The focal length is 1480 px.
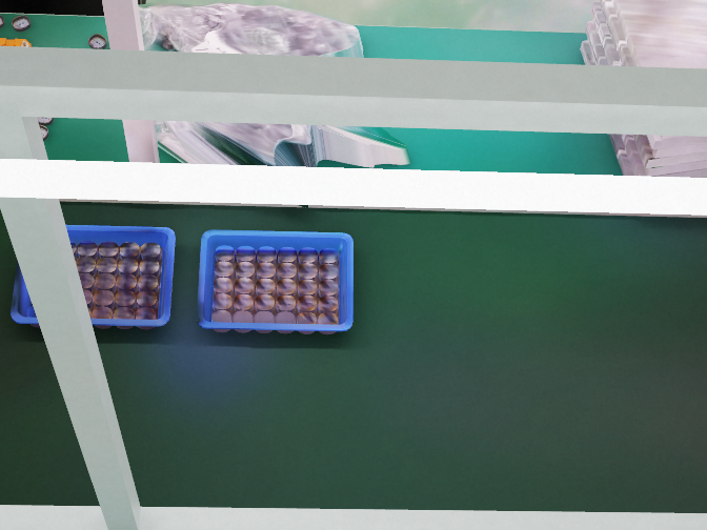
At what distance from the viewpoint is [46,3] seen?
287.3 centimetres

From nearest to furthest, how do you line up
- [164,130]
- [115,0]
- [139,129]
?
[115,0] → [139,129] → [164,130]

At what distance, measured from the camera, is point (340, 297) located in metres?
2.235

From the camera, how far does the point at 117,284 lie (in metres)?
2.208

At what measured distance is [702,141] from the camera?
2.163m

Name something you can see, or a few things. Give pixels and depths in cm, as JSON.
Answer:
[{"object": "blue tray", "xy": [317, 243], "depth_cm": 225.6}]

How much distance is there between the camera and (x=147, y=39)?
7.871 ft

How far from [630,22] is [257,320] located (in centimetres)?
71.2

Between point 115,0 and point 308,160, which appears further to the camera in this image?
point 308,160

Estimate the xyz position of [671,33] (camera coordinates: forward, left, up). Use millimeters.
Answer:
(2212, -475, 346)

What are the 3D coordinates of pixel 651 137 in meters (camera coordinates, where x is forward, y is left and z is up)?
(2.150, -0.434, 0.186)

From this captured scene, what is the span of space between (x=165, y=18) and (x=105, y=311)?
51.8 centimetres

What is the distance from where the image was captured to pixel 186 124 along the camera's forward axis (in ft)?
7.312

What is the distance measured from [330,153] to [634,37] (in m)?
0.491

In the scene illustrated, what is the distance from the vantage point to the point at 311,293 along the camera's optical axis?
221.2 cm

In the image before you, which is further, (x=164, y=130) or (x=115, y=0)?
(x=164, y=130)

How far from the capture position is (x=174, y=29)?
94.49 inches

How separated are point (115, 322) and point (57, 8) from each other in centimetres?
93.2
